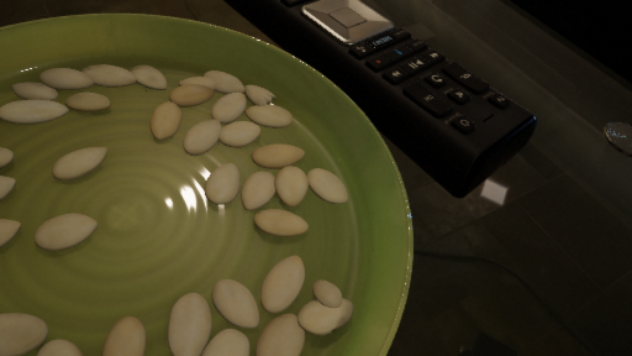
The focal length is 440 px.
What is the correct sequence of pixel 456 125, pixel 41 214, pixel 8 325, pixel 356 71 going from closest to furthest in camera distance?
pixel 8 325 → pixel 41 214 → pixel 456 125 → pixel 356 71

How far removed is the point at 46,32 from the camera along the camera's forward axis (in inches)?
7.07

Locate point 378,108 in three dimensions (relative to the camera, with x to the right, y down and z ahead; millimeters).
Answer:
(26, -29, 186)

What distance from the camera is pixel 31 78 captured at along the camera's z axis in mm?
181

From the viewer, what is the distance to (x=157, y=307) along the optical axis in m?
0.13

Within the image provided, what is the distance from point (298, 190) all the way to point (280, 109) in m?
0.04

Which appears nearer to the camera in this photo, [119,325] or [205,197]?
[119,325]

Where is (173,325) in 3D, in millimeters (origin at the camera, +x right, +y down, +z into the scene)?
(-40, 42, 125)

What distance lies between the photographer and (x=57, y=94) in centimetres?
17.8

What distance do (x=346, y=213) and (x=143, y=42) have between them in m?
0.12

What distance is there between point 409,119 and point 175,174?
9.2 cm

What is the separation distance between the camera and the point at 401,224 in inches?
5.65

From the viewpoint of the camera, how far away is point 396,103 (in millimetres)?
179

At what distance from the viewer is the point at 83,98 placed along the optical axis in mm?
177

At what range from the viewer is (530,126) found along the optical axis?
0.595 ft

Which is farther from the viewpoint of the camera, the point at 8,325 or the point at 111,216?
the point at 111,216

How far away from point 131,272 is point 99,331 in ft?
0.06
